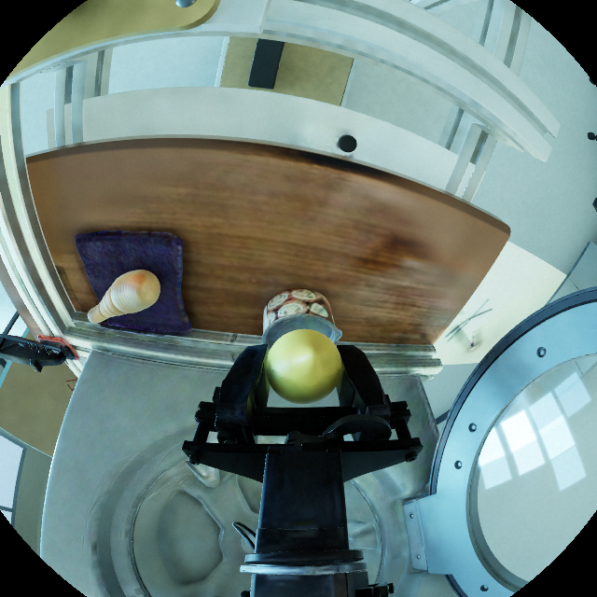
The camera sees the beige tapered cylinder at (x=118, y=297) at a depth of 15.5 centimeters.
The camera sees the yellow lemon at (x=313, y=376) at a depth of 10.9 centimeters.
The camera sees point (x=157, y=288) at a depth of 15.8 centimeters.
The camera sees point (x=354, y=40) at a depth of 6.9 centimeters.
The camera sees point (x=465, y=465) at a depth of 12.9 centimeters.
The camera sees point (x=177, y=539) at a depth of 17.1 centimeters.
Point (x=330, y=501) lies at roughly 6.2 centimeters from the camera.
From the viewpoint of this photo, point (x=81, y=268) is 18.0 centimeters away.
